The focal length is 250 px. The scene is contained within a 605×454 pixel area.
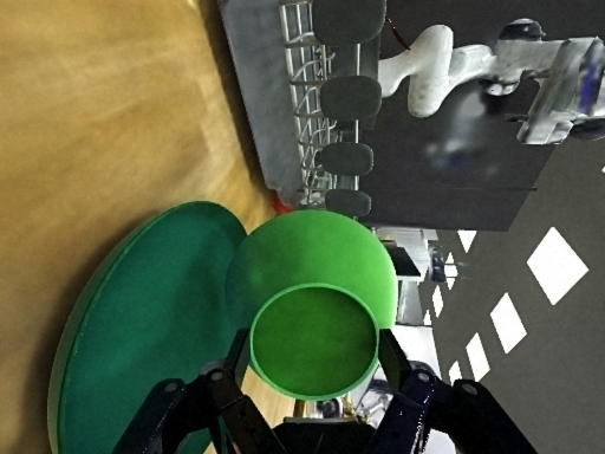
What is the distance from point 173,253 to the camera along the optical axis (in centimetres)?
17.1

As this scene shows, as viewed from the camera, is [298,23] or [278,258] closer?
[278,258]

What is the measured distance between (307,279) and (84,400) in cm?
12.3

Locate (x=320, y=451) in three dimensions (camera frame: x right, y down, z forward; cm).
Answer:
(0.6, 7.7, 8.5)

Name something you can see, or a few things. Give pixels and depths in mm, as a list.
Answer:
- grey dish rack [277, 104]: 305 mm
- bright green bowl [337, 268]: 161 mm

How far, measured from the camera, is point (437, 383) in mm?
118

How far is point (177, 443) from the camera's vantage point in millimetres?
108

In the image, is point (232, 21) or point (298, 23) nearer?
point (232, 21)

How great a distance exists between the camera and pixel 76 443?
114 millimetres

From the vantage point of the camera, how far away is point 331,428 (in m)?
0.094

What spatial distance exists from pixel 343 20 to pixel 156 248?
0.719 feet

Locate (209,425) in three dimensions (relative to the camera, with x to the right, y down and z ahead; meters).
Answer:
(-0.042, 0.089, 0.112)

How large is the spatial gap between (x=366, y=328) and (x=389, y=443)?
0.264ft

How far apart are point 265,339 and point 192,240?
0.299 ft

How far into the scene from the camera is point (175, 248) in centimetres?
17.3

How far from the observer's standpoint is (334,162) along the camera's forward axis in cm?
28.0

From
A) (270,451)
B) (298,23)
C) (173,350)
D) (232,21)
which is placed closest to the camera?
(270,451)

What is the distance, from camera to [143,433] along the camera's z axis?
8.9 centimetres
